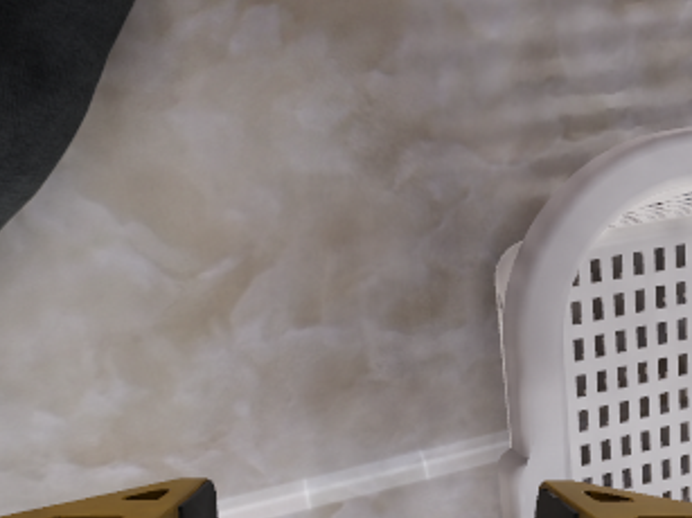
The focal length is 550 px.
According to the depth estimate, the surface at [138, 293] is 20 centimetres from the camera.
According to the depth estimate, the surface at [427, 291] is 22 centimetres from the camera.
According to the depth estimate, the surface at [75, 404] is 21 centimetres from the camera.
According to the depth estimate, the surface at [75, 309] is 20 centimetres from the camera.
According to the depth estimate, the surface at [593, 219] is 11 centimetres from the camera.
